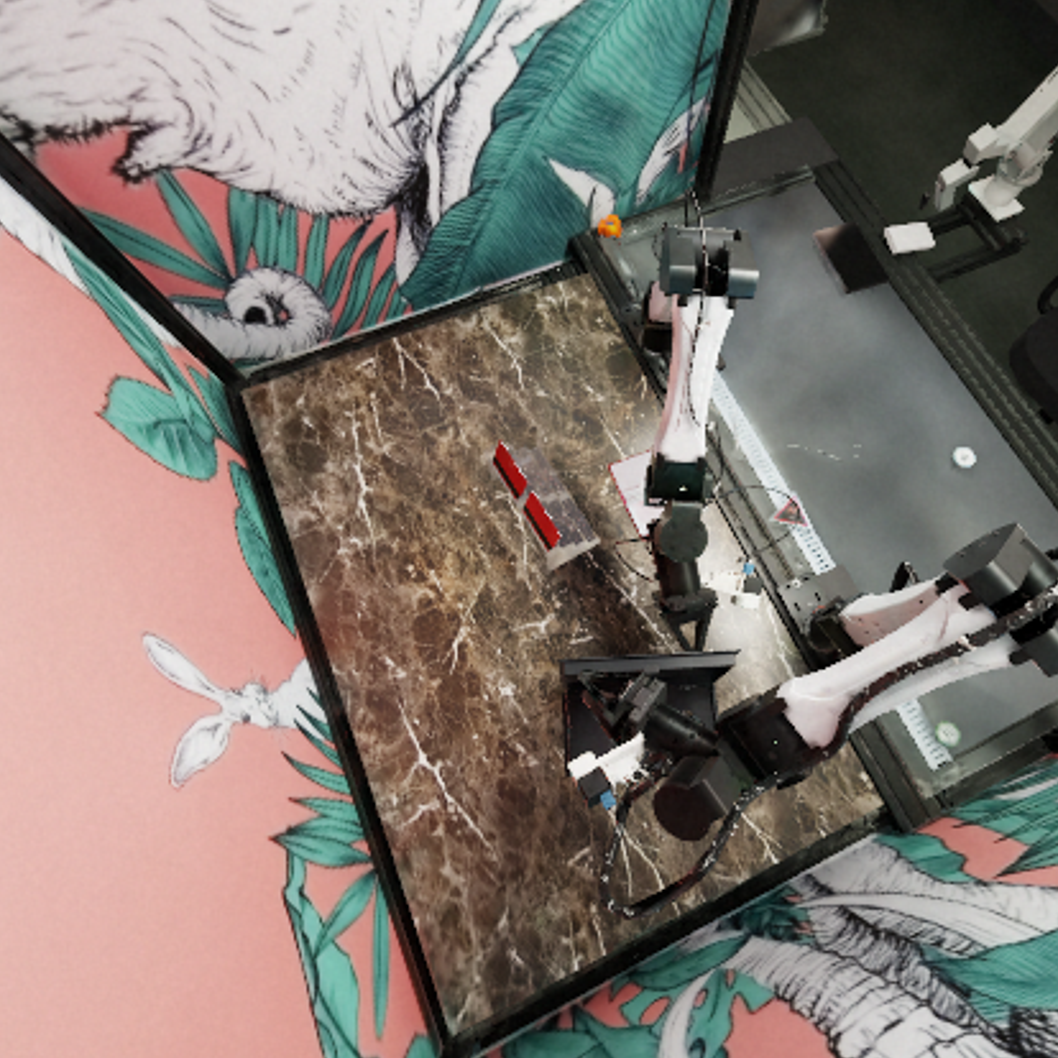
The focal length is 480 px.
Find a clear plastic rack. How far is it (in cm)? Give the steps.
Location: (578, 537)
Edges: (520, 447), (574, 556)
Apparent span = √((574 - 520)² + (556 - 447)²) = 122 px
Real span ≈ 21.2 cm
Depth = focal length · real span / apparent span = 480 · 21.2 / 122 = 83.4 cm
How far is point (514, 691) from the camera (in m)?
0.761
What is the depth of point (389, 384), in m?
0.893
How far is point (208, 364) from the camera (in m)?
0.867
